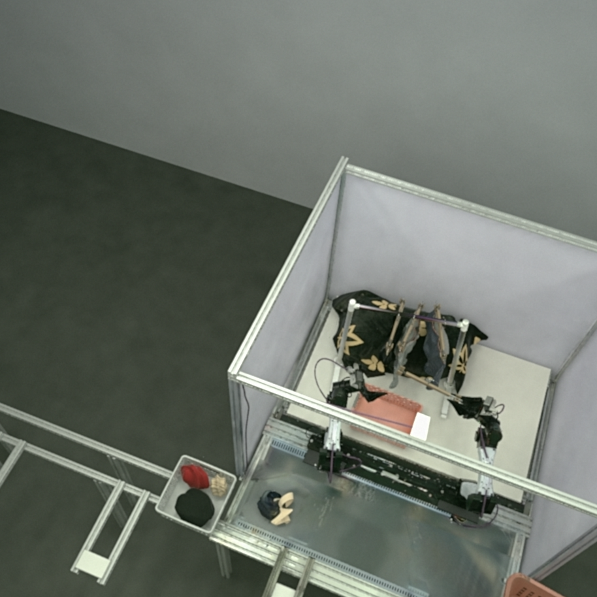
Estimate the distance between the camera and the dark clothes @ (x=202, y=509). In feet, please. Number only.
10
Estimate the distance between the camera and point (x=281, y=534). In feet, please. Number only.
10
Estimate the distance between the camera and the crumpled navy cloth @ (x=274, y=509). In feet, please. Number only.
10
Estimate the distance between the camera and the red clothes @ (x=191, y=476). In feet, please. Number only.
10
